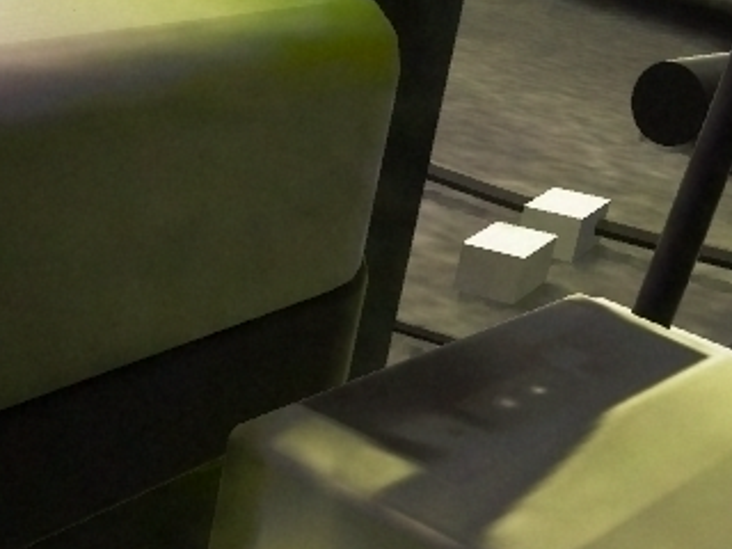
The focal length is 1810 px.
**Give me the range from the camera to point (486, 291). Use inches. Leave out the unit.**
42.3

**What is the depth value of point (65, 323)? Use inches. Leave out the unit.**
22.1

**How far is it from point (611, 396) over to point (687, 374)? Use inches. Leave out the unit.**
2.1

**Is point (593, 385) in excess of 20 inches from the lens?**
yes

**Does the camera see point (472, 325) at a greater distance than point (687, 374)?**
yes

